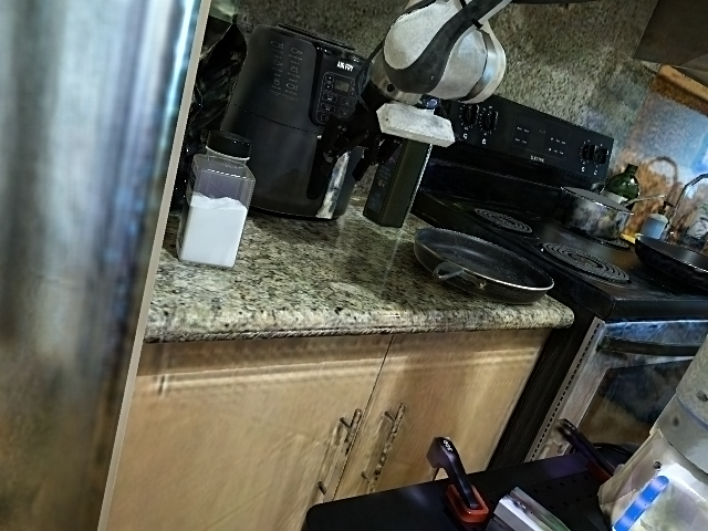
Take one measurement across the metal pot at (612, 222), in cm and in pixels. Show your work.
Actual size: about 20.3 cm
Edge pixels: (554, 203), (623, 228)
Size in the image = sqrt((623 - 554)^2 + (228 - 203)^2) = 73 px
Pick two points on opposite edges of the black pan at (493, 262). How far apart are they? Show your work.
Actual size: about 24.6 cm
Edge pixels: (413, 242), (546, 292)
Size in the image = sqrt((546 - 413)^2 + (292 - 242)^2) = 142 px
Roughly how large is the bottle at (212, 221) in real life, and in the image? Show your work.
Actual size: about 14.6 cm
Edge pixels: (203, 265), (227, 154)
Size in the image = sqrt((227 - 203)^2 + (265 - 154)^2) = 114 px
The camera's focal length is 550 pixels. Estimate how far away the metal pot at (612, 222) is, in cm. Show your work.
Distance from the camera = focal length * actual size / size in the image = 550 * 20.3 / 73 = 152.9 cm
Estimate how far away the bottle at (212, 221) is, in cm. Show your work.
Distance from the camera = focal length * actual size / size in the image = 550 * 14.6 / 114 = 70.4 cm
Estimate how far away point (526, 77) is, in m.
1.549
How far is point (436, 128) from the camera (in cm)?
81.8
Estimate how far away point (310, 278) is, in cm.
79.2
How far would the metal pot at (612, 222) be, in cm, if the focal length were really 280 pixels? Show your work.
Distance from the camera = focal length * actual size / size in the image = 280 * 20.3 / 73 = 77.9 cm
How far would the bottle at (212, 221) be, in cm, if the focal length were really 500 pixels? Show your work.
Distance from the camera = focal length * actual size / size in the image = 500 * 14.6 / 114 = 64.0 cm
